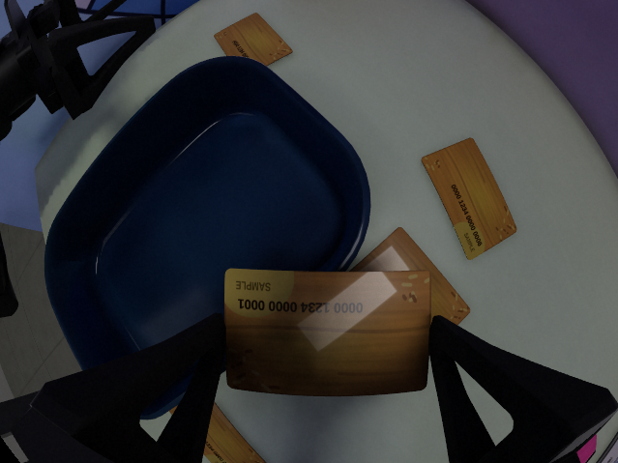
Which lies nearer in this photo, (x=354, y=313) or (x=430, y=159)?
(x=354, y=313)

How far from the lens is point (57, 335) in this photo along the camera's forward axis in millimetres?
1040

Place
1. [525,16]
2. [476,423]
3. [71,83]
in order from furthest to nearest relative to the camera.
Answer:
1. [525,16]
2. [71,83]
3. [476,423]

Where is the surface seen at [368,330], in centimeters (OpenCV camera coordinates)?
(2.4, 4.0, 10.4)

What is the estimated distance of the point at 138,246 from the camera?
207 millimetres

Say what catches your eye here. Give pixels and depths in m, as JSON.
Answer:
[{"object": "wood-patterned credit card", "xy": [336, 348], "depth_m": 0.104}]

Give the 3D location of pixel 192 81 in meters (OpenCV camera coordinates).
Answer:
(-0.087, -0.107, 0.165)

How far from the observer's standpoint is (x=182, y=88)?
0.17 m

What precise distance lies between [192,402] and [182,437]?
0.01 meters

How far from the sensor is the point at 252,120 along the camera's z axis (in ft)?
0.68

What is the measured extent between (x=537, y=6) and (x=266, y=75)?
0.27 meters

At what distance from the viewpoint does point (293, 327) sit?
0.11 metres

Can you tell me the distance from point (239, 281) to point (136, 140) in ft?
0.49

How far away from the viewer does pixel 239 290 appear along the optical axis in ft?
0.36

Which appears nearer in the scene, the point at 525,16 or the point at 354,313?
the point at 354,313

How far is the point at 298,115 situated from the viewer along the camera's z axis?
153 mm

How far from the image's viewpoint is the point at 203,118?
20.3 cm

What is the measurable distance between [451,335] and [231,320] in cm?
8.6
